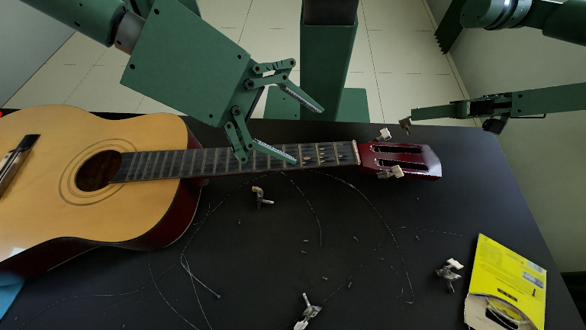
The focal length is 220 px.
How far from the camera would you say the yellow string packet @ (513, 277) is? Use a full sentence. The distance from the camera to the yellow string packet @ (513, 277) comes out to 36.0 cm.
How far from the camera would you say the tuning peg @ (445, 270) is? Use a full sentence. The distance from the camera to the tuning peg @ (445, 270) comes out to 36.0 cm.
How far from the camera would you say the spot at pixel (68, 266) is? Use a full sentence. The distance from the camera to the spot at pixel (68, 266) comes out to 39.7 cm.
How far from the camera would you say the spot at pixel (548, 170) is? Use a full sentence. The distance from the camera to the spot at pixel (548, 170) comes out to 103.6 cm.
